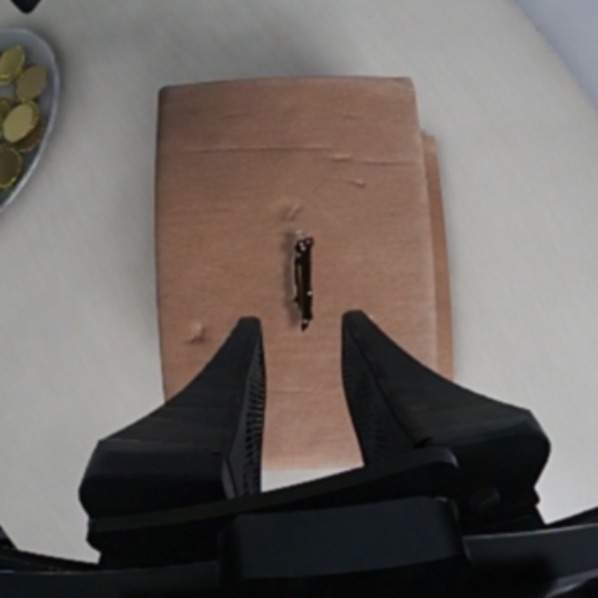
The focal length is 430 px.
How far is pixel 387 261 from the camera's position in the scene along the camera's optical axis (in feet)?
0.632

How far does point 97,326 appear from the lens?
298 mm

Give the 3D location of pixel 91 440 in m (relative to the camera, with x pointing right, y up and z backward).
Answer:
(-0.165, -0.113, -0.299)

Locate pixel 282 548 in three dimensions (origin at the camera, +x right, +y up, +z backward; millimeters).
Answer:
(-1, -19, -29)

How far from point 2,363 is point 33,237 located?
110 mm

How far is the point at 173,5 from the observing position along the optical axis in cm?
29.6

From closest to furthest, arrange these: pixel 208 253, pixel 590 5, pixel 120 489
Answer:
pixel 120 489, pixel 208 253, pixel 590 5

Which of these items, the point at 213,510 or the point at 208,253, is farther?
the point at 208,253

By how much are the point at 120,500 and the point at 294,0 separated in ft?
1.211

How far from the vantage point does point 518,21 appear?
0.296 meters

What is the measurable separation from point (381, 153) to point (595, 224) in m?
0.235

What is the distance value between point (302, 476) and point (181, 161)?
23.1 cm

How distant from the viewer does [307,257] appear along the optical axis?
29.4 centimetres

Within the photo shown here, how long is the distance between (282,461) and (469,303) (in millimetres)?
185

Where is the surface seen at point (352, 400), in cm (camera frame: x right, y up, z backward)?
(1.5, -2.8, -11.5)

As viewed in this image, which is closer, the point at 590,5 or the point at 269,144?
the point at 269,144

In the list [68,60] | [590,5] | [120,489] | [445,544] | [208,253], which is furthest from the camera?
[68,60]

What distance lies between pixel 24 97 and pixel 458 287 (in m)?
0.390

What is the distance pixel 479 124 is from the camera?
0.296 m

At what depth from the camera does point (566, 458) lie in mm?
297

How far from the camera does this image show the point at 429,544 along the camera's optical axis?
2.8 cm

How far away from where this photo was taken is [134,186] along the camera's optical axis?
297 mm
